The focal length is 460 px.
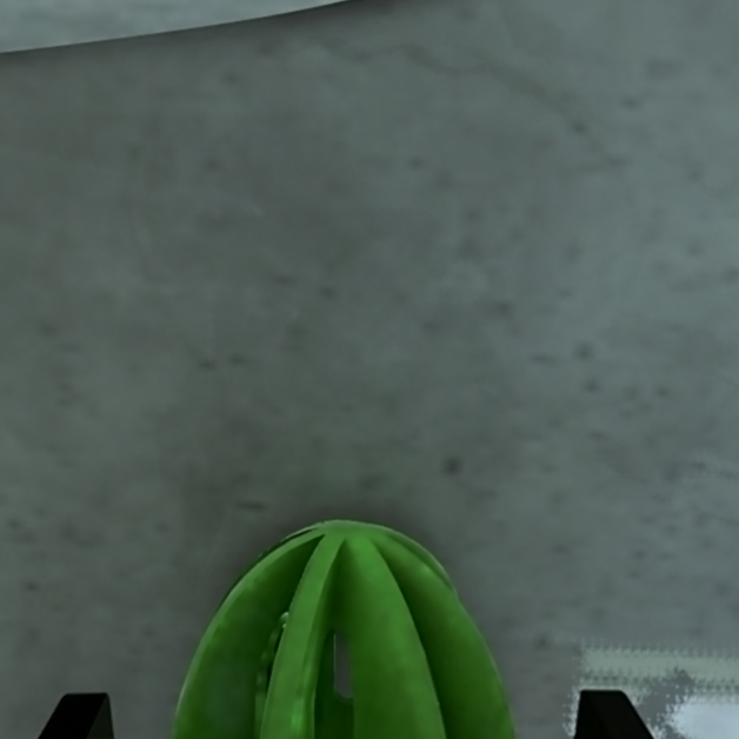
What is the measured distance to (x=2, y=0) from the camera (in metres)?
0.067

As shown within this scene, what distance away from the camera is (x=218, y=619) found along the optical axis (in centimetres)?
7.8

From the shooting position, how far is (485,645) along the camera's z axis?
85 millimetres

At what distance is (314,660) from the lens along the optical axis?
0.246 ft

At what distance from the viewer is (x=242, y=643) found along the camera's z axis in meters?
0.080

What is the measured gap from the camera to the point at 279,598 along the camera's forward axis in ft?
0.272

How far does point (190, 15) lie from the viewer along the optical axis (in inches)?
2.85
